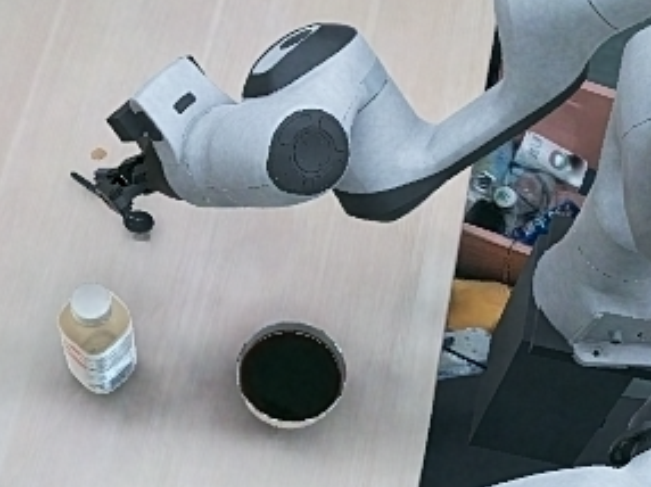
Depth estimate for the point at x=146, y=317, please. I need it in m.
1.77

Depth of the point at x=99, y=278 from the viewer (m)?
1.79

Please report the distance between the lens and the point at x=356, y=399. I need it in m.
1.75

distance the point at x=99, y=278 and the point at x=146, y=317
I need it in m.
0.07

